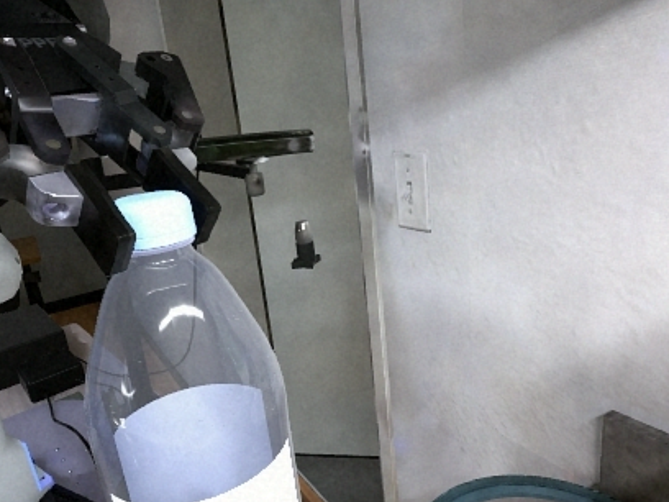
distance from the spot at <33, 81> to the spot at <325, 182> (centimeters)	148.4
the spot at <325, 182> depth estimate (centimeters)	165.0
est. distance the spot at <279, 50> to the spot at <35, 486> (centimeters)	132.8
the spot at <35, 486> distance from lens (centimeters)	64.4
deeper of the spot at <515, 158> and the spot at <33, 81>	spot at <515, 158>
